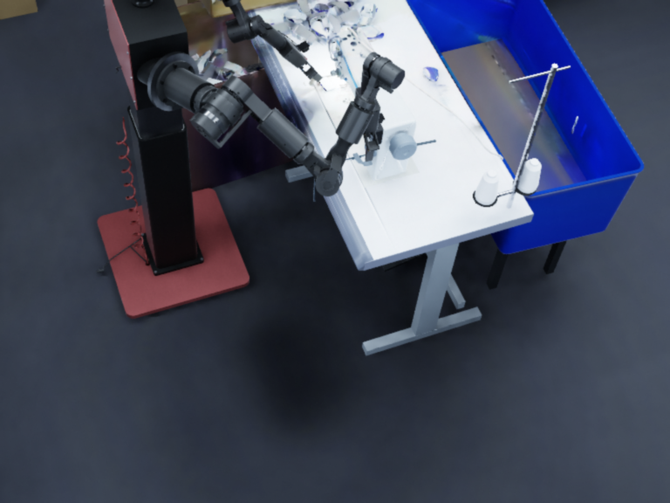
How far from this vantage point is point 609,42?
15.670ft

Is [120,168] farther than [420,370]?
Yes

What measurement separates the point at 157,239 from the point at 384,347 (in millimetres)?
899

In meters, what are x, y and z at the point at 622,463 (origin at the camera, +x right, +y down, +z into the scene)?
(0.988, 0.727, 3.620)

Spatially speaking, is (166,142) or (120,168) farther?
(120,168)

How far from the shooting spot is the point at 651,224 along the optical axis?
420.6 centimetres

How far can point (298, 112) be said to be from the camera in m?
3.449

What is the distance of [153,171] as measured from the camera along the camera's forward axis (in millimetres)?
3429

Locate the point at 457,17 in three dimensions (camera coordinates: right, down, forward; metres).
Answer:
(0.465, -0.885, 3.995)

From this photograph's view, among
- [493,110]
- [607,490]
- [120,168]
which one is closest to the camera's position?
[607,490]

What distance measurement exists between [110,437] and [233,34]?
1417 millimetres

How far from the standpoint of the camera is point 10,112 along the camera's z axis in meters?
4.335

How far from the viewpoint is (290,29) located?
143.27 inches

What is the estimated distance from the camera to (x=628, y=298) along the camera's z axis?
4.002 meters

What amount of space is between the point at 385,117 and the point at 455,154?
0.361m

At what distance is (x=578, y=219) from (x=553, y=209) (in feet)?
0.552

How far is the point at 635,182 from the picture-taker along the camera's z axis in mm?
4325

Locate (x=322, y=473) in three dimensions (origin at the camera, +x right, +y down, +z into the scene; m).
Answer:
(-0.042, 0.745, 3.533)

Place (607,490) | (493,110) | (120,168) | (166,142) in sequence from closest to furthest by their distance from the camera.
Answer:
(166,142) < (607,490) < (493,110) < (120,168)

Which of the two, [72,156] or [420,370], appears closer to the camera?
[420,370]

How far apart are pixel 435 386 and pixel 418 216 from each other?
0.781 m

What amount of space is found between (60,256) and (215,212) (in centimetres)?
60.2

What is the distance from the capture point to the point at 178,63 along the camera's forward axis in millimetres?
2866
